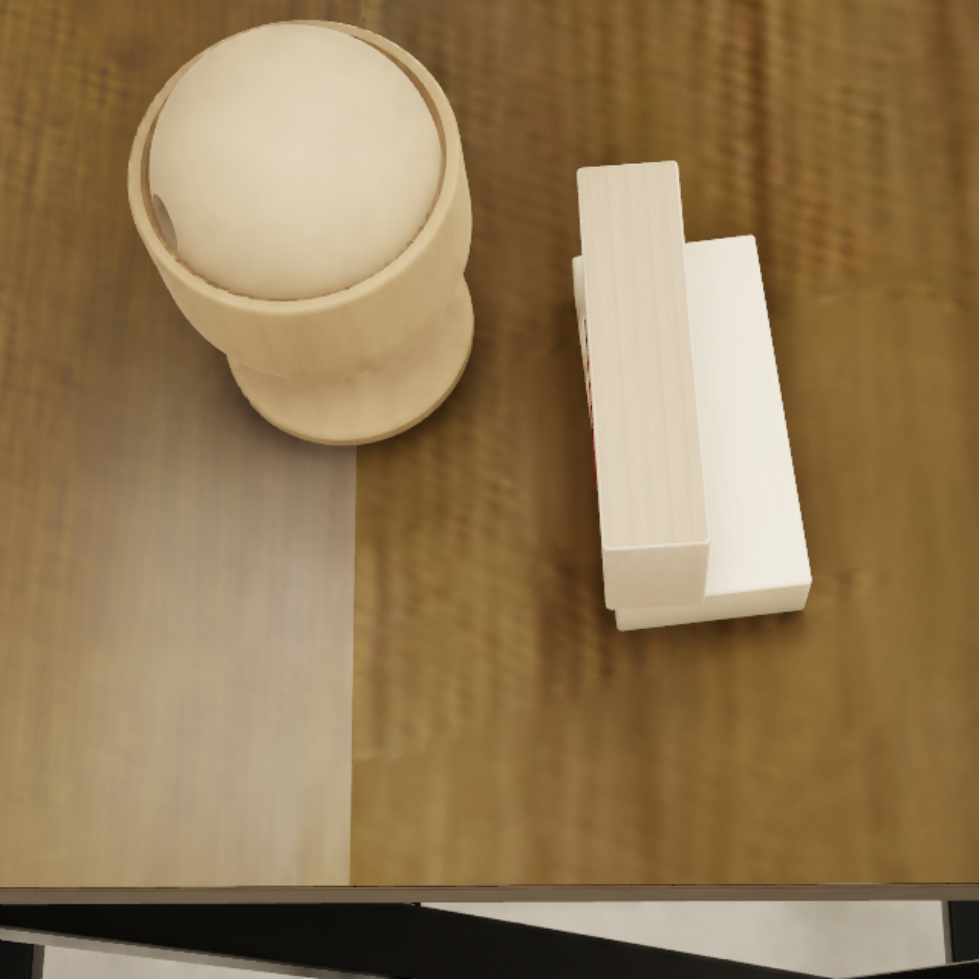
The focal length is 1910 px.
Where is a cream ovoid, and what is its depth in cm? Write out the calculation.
Position in the image: (311, 153)
Endpoints: (154, 208), (431, 116)
Size in pixels = √((431 - 154)² + (208 - 116)²) = 292 px
True size ≈ 4.1 cm
Distance from the camera = focal length × true size / size in pixels = 1910 × 4.1 / 292 = 26.8 cm
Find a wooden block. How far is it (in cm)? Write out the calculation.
Position in the image: (660, 568)
Endpoints: (624, 165), (661, 606)
Size in pixels = √((661 - 624)² + (606 - 165)²) = 443 px
True size ≈ 6.6 cm
Distance from the camera = focal length × true size / size in pixels = 1910 × 6.6 / 443 = 28.5 cm
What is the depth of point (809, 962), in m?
0.98
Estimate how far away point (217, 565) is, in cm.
31.4
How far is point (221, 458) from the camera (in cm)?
32.1
